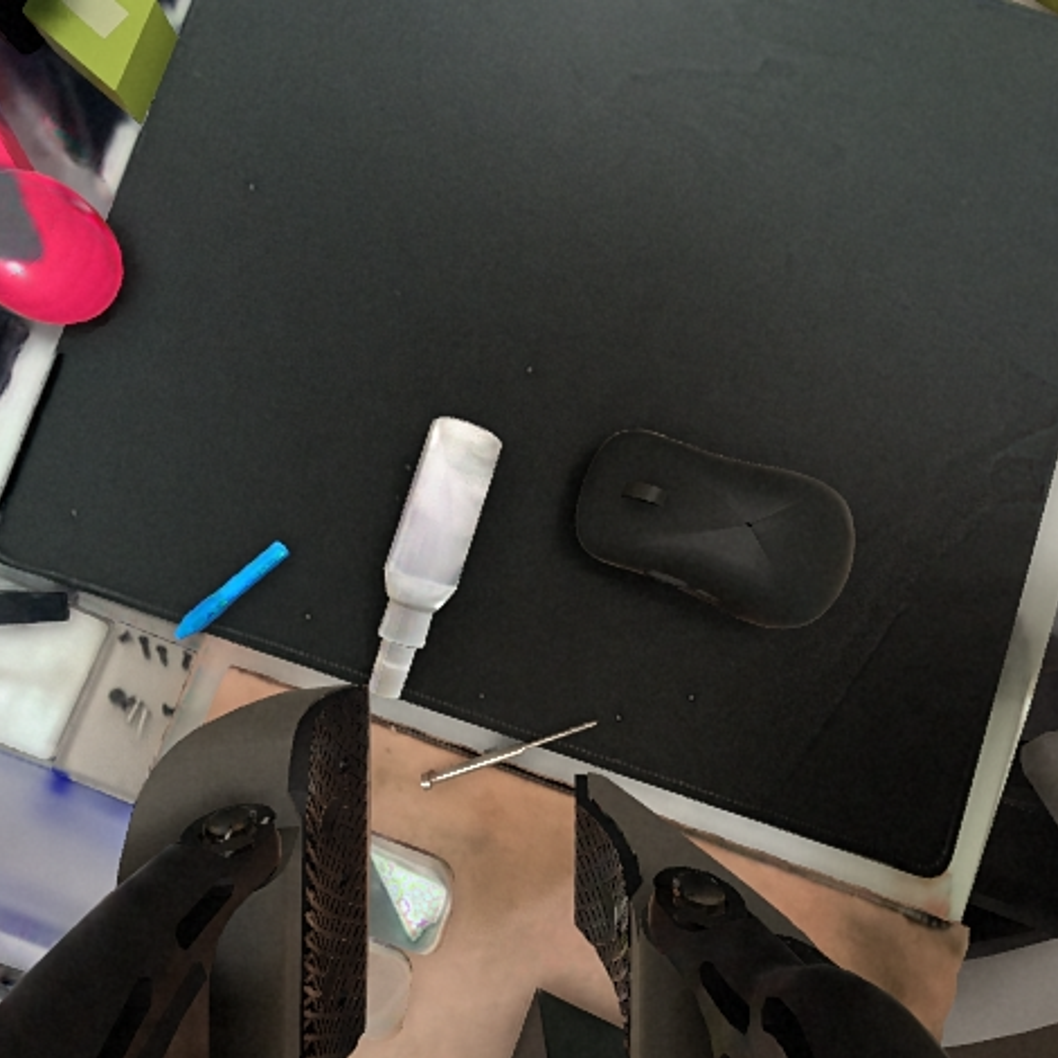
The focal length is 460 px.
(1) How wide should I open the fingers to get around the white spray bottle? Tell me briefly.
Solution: Around 29 mm across.
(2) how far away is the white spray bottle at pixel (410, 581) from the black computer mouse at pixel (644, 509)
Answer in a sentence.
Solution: The distance is about 95 mm.
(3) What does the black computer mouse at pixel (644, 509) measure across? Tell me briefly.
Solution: Something like 56 mm.
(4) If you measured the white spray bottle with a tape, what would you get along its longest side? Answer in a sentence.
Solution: It comes to about 111 mm.
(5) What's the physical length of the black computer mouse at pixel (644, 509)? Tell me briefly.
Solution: Around 107 mm, longest side.
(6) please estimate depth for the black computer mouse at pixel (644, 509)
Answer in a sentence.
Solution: I'd estimate 181 mm.
